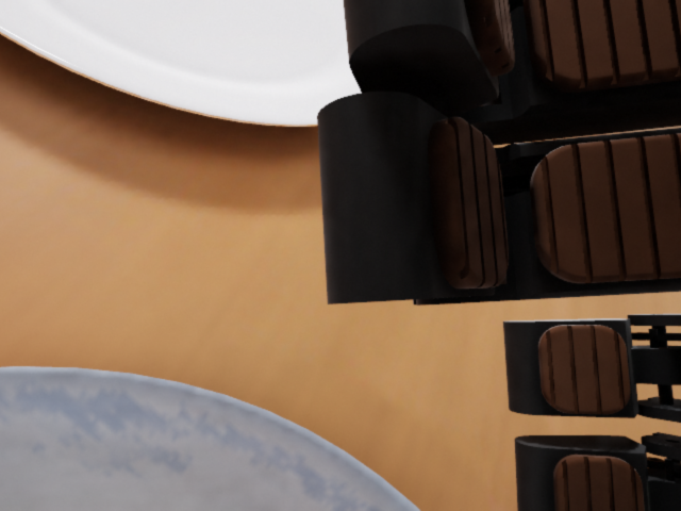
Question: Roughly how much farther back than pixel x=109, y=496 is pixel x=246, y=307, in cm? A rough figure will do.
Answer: 6 cm.

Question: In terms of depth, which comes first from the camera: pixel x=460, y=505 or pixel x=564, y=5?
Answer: Pixel x=564, y=5.

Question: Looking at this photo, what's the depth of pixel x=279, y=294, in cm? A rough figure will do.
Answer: 16 cm.

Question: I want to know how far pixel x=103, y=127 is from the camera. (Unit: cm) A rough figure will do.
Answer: 17 cm.

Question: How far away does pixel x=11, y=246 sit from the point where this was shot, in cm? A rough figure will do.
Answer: 13 cm.

